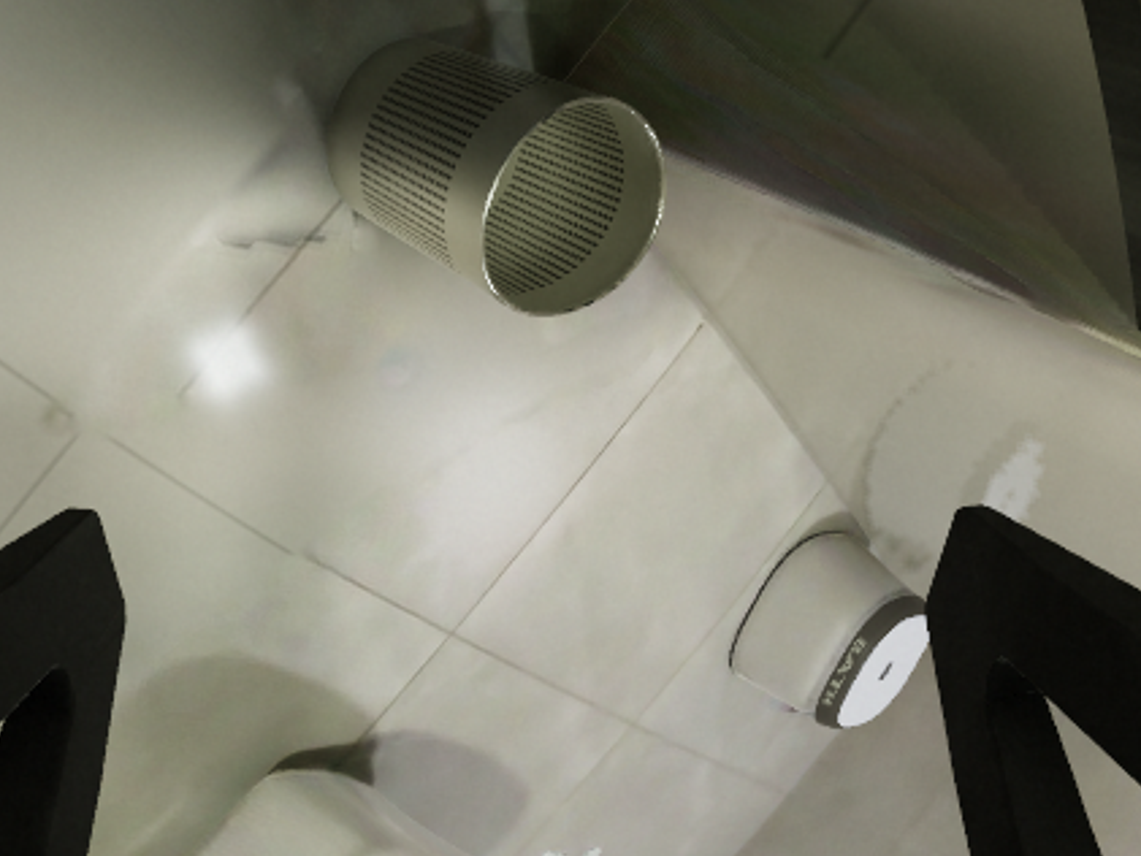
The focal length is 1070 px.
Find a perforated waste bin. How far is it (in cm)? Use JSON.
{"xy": [567, 209], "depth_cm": 104.9}
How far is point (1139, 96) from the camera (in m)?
0.492
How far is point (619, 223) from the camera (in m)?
0.995
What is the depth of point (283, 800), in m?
1.312
